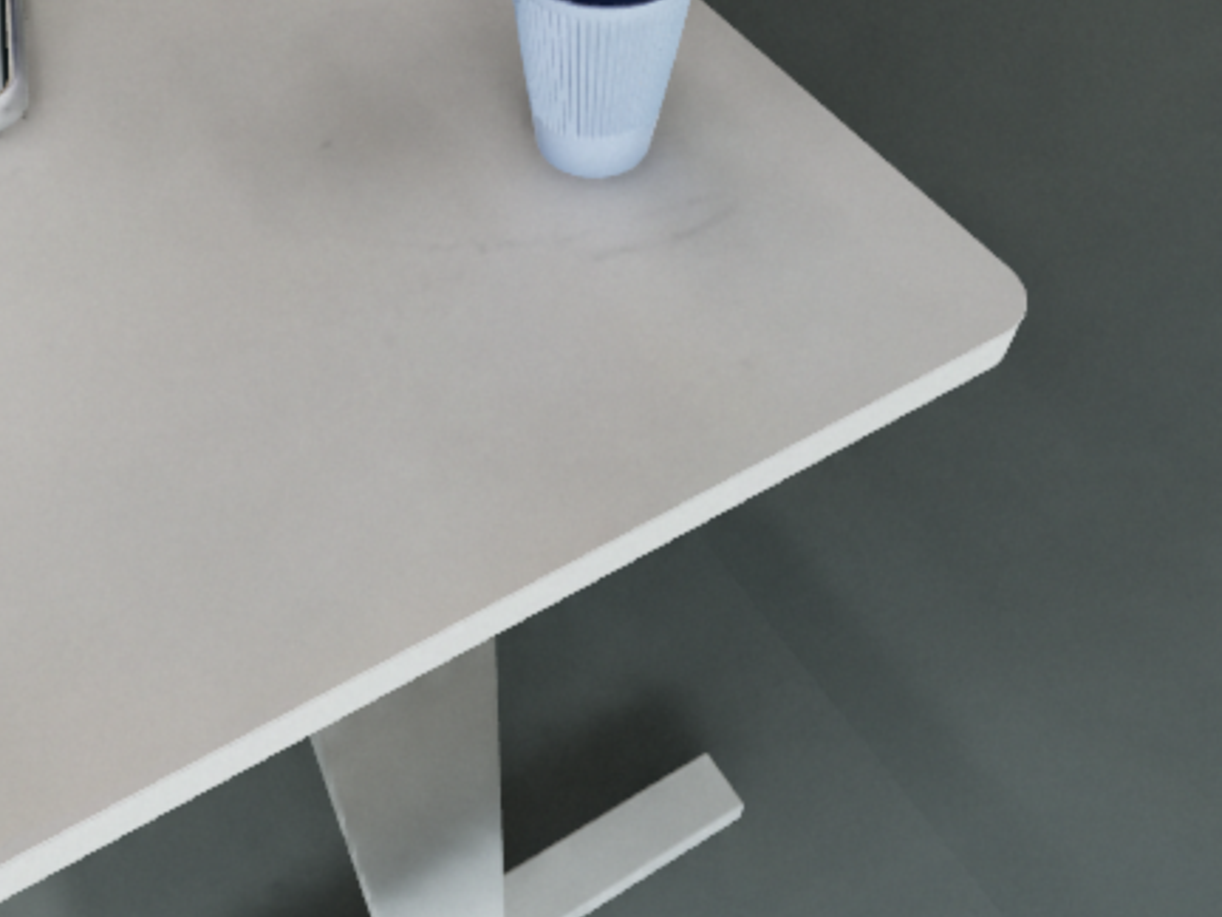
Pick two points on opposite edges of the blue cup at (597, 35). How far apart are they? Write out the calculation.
Physical size ~ 7.2 cm
Endpoints: (515, 14), (675, 55)
Size in pixels = sqrt((675 - 515)**2 + (55 - 14)**2) = 165 px
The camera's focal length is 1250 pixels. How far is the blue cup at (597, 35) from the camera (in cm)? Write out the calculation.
Depth = focal length * physical size / size in pixels = 1250 * 7.2 / 165 = 54.5 cm
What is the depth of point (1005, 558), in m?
1.315
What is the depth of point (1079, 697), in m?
1.221
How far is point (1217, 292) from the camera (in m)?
1.536
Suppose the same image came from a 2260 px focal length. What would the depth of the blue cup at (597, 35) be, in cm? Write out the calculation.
Depth = focal length * physical size / size in pixels = 2260 * 7.2 / 165 = 98.6 cm
